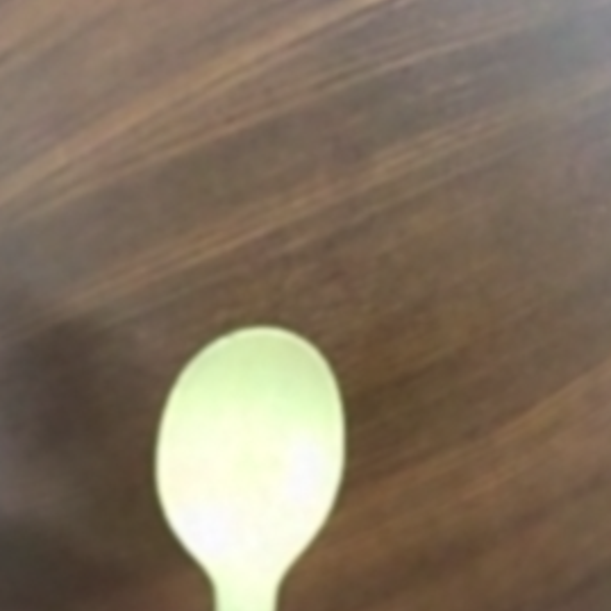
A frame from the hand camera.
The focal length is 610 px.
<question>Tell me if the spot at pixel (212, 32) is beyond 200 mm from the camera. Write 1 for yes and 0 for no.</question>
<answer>0</answer>
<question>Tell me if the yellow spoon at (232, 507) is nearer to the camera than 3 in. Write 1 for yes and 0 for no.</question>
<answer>0</answer>
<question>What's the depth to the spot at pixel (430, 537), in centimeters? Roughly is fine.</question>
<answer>18 cm</answer>
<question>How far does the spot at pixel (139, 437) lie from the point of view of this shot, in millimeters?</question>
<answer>155 mm</answer>
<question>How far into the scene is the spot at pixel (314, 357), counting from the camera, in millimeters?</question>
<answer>96 mm</answer>
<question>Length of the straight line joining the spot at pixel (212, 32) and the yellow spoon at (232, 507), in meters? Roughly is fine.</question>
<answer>0.10 m</answer>
